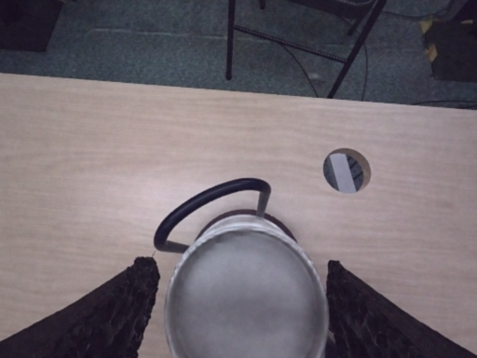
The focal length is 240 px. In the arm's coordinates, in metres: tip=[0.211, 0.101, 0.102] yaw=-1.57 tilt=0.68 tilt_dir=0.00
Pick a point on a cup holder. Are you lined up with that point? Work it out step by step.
Cup holder: at (176, 214)
Going straight down, the gripper lands at: (240, 268)
Error right in the picture ≈ -0.032 m
Error up in the picture ≈ 0.024 m
Picture right, in the arm's axes = (cos(yaw), sin(yaw)) = (cos(-1.57), sin(-1.57)) = (0.001, -1.000)
Picture up, in the arm's axes = (-sin(yaw), cos(yaw)) = (1.000, 0.001)
Move = error right × picture right + error up × picture up = -0.032 × (0.001, -1.000) + 0.024 × (1.000, 0.001) = (0.024, 0.032) m
New position = tip + move = (0.211, 0.101) + (0.024, 0.032) = (0.235, 0.133) m
Distance to move = √(0.024² + 0.032²) = 0.040 m
Lined up (within 0.02 m)? 0.040 ≥ 0.02, so no
